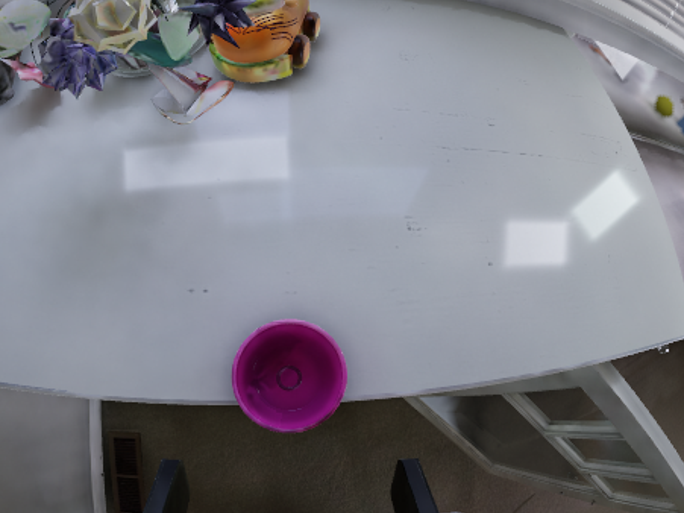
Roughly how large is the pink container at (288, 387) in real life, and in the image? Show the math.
Actual size: about 5.8 cm
Edges: (232, 375), (347, 375)
Apparent size = 347 - 232 = 115 px
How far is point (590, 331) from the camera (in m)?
0.22
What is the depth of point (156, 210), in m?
0.25
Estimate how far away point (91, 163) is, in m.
0.26
